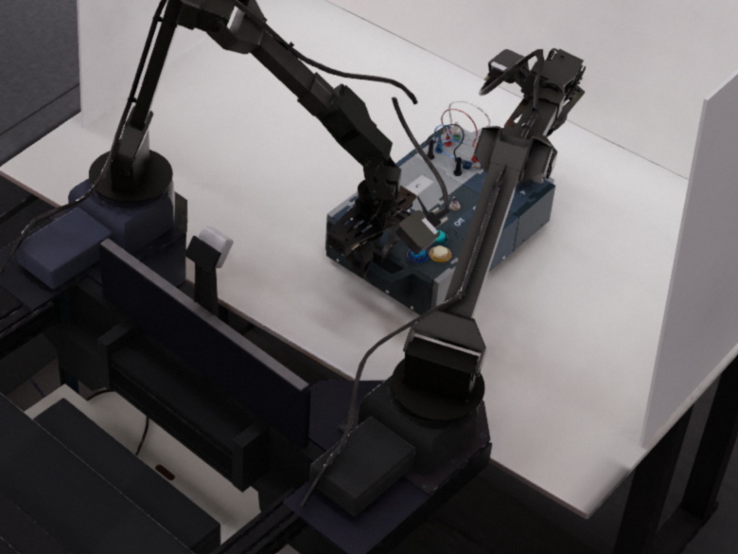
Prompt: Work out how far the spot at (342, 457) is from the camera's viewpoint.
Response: 2.07 m

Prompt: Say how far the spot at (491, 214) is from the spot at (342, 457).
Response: 0.37 m

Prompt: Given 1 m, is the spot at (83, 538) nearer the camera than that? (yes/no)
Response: no

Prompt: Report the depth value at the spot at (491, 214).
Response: 2.12 m

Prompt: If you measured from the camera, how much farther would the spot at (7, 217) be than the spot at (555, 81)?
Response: 0.63 m

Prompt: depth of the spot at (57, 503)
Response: 2.12 m

